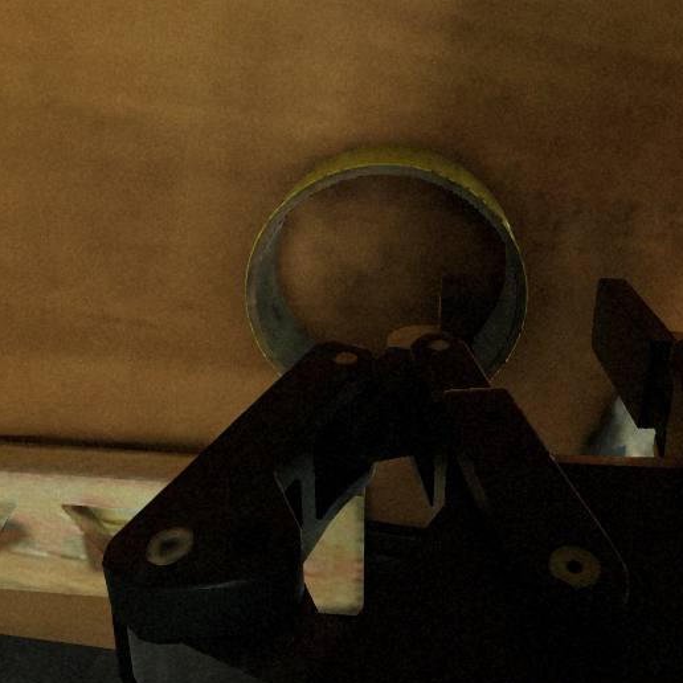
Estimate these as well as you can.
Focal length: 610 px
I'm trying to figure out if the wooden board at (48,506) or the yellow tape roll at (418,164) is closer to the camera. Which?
the yellow tape roll
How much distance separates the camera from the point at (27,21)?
approx. 17.8 cm
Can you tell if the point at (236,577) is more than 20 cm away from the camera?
nope
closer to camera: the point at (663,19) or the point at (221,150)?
the point at (663,19)
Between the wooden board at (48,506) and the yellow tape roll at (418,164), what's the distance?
approx. 17.6 cm
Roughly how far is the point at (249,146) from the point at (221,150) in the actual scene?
approx. 0.9 cm
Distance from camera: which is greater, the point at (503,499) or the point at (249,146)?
the point at (249,146)
